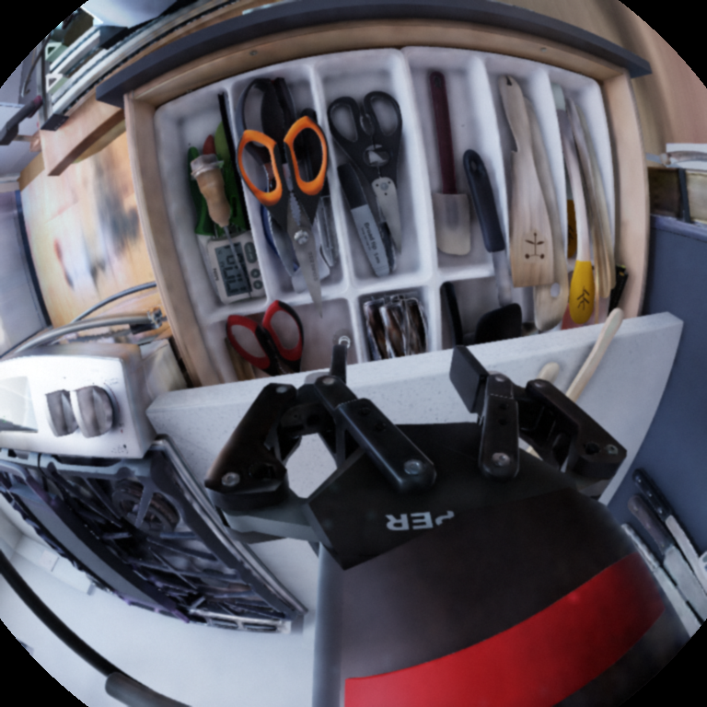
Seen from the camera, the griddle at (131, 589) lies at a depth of 41 cm.
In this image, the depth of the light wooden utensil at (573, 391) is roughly 25 cm.
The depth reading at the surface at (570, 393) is 25 cm.
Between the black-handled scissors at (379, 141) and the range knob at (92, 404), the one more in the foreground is the range knob.
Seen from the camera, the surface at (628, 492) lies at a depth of 35 cm.
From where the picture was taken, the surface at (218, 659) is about 41 cm away.
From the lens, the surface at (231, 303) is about 36 cm away.
